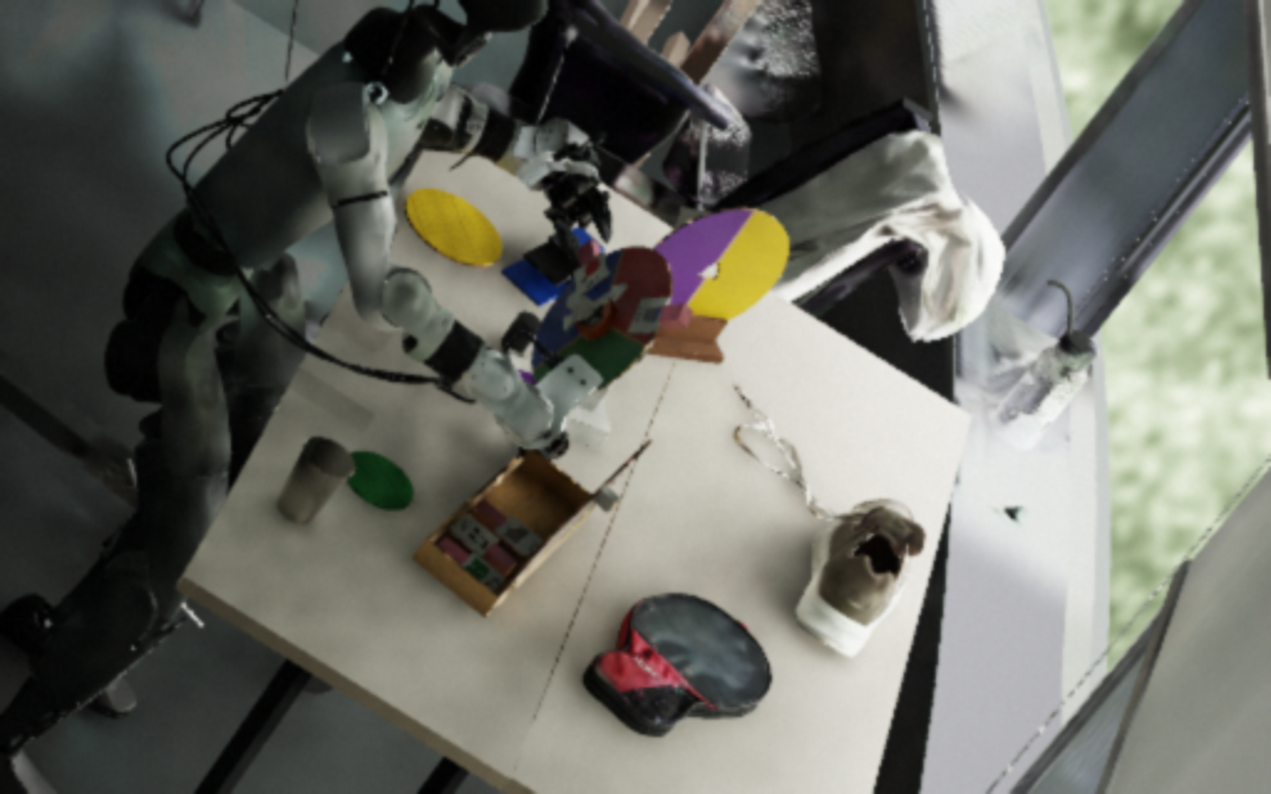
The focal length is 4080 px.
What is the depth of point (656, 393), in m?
4.890
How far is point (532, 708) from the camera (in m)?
4.313
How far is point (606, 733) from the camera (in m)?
4.349
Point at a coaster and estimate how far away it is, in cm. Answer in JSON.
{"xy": [386, 495], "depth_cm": 444.4}
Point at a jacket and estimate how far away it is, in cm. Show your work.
Pixel: (867, 204)
Edges: (831, 166), (926, 339)
Apparent size = sqrt((926 - 831)**2 + (339 - 166)**2) = 197 px
Actual size ~ 28.0 cm
Distance = focal length * actual size / apparent size = 4080 * 28.0 / 197 = 579.9 cm
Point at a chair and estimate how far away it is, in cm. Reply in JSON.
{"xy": [678, 88], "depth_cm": 572.4}
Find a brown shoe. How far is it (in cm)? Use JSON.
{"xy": [865, 559], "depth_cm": 465.2}
